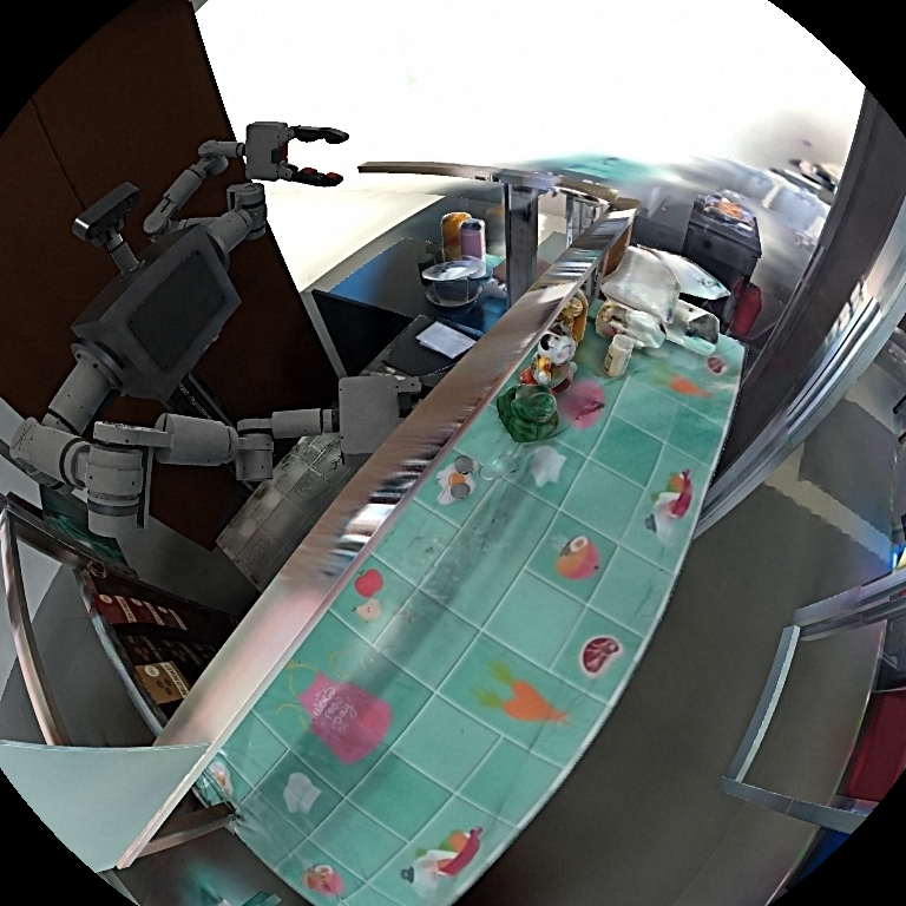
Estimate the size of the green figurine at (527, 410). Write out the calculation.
Actual size ≈ 8.8 cm
Opposite edges: (521, 384), (534, 441)
Apparent size = √((534 - 521)² + (441 - 384)²) = 58 px
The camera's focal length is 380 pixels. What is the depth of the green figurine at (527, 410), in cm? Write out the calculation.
Distance = focal length × actual size / apparent size = 380 × 8.8 / 58 = 57.7 cm
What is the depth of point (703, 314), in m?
0.629
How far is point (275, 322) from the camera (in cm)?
147.7
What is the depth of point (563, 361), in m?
0.546
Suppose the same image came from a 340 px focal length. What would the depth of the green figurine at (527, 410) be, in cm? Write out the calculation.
Distance = focal length × actual size / apparent size = 340 × 8.8 / 58 = 51.6 cm
